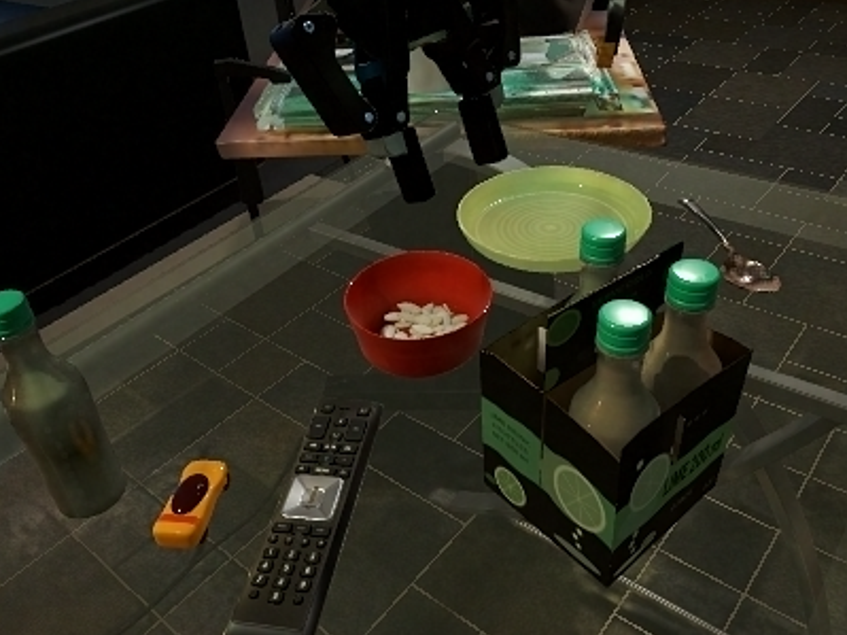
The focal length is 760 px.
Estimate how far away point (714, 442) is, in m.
0.456
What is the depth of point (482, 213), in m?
0.799
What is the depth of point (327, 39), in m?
0.347
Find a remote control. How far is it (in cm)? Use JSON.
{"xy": [298, 604], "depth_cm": 42.0}
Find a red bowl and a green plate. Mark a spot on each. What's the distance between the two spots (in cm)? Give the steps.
Red bowl: at (459, 285), depth ≈ 65.2 cm
Green plate: at (550, 217), depth ≈ 78.0 cm
Offset in the image plane ≈ 12.7 cm
Depth offset = 78.0 - 65.2 = 12.8 cm
Total distance = sqrt(offset in the image plane^2 + depth offset^2) = sqrt(12.7^2 + 12.8^2) = 18.0 cm
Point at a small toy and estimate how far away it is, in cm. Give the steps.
Pixel: (187, 517)
Edge pixels: (172, 547), (215, 460)
Size in pixels = sqrt((215 - 172)^2 + (547 - 460)^2) = 97 px
Physical size ≈ 6.6 cm
Depth = focal length * physical size / size in pixels = 760 * 6.6 / 97 = 51.7 cm
